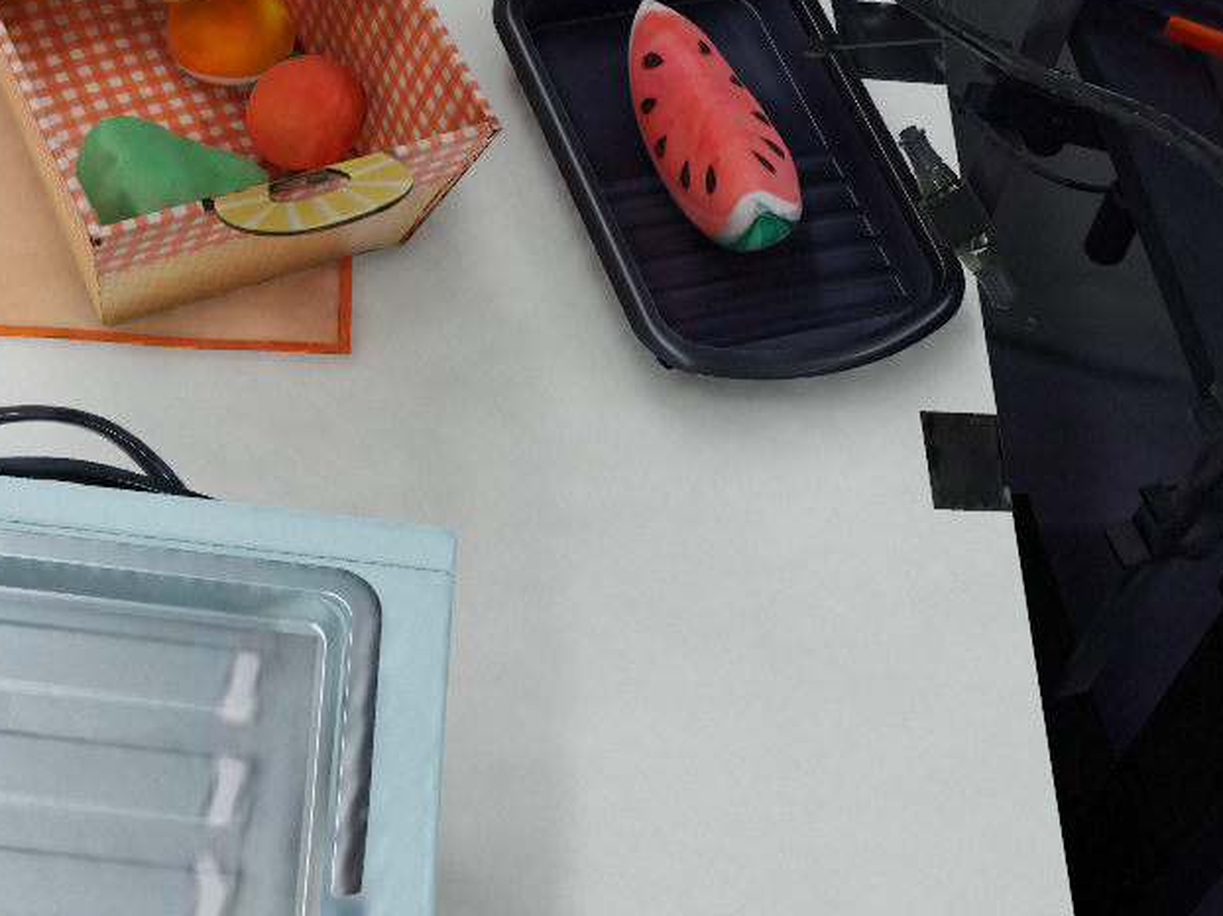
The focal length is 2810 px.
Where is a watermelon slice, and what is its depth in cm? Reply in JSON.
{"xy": [754, 170], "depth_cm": 119.7}
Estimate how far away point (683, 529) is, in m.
1.157
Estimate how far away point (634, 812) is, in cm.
107.7
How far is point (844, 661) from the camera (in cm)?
112.7
